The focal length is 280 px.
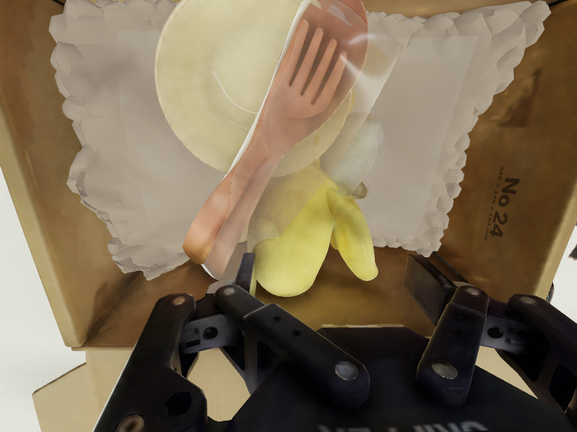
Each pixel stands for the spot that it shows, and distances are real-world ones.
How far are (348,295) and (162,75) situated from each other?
0.497ft

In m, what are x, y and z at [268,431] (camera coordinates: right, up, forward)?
(-0.004, -0.049, 0.063)

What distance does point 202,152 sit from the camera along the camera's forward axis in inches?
5.41

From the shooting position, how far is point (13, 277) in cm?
22.3

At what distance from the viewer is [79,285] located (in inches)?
5.33

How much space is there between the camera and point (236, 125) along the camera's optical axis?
0.155 meters

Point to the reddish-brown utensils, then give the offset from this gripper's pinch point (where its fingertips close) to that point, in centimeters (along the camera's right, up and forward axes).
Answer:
[282, 150], offset (-2.7, 5.4, -5.1)

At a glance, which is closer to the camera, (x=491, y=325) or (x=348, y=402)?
(x=348, y=402)

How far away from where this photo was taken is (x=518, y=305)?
0.355 ft

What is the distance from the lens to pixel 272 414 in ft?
0.220

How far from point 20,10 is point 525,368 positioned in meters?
0.234

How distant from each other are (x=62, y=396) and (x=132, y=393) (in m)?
0.115

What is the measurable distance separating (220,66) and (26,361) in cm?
30.8

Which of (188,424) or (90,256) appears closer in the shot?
(188,424)

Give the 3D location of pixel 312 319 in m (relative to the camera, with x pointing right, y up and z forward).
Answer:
(0.013, -0.058, 0.156)

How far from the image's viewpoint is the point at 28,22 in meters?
0.109

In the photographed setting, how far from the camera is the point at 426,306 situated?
5.44 inches

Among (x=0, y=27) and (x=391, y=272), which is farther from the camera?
(x=391, y=272)
